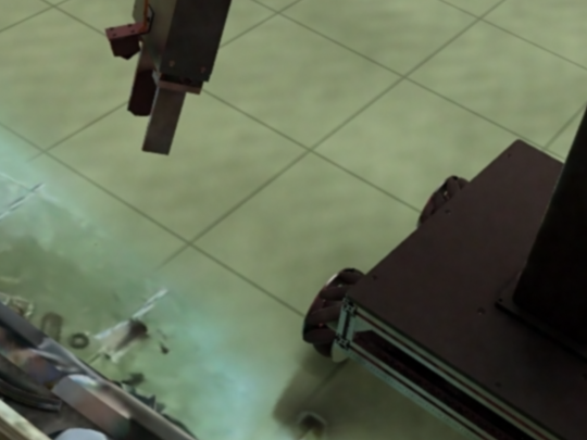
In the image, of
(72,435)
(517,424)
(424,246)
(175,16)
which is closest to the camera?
(175,16)

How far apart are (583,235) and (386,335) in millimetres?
336

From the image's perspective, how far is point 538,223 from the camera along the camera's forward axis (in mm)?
1612

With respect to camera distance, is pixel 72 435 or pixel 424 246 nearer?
pixel 72 435

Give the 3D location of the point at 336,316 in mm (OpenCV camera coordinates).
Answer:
(73, 163, 1572)

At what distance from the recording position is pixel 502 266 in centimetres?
152.5

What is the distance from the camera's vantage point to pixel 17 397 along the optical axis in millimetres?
919

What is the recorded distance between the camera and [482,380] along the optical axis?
1.349m

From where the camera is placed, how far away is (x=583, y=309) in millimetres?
1364

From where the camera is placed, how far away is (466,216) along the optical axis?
63.21 inches

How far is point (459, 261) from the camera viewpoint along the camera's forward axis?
1.524 meters

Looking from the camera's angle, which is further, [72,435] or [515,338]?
[515,338]

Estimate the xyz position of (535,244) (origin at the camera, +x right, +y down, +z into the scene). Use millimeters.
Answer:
(358, 37, 1367)

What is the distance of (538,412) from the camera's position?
1317mm

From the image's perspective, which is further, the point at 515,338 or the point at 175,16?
the point at 515,338

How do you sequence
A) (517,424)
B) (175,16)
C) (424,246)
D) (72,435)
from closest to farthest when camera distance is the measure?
1. (175,16)
2. (72,435)
3. (517,424)
4. (424,246)

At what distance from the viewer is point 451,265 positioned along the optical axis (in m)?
1.515

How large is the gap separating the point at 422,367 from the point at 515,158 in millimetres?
470

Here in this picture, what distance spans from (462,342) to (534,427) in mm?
164

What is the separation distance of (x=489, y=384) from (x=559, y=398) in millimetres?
104

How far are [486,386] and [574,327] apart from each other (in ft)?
0.566

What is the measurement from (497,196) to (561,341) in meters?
0.342

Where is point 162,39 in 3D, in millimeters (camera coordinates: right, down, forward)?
(-108, -149, 790)
